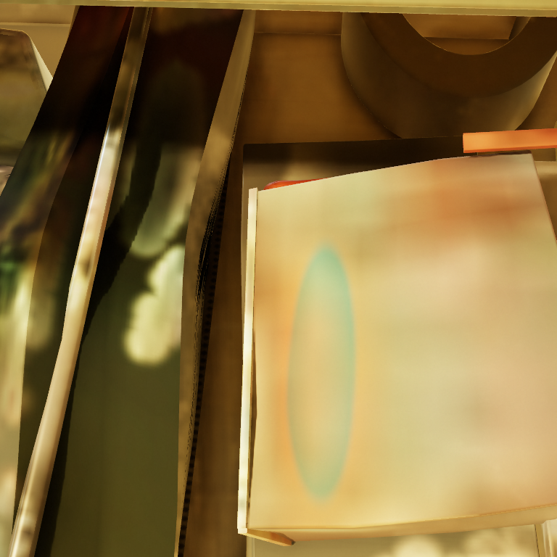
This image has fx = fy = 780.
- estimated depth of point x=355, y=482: 200 millimeters
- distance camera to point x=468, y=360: 199 millimeters
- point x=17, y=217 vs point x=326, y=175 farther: point x=326, y=175
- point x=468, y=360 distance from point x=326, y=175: 112 millimeters
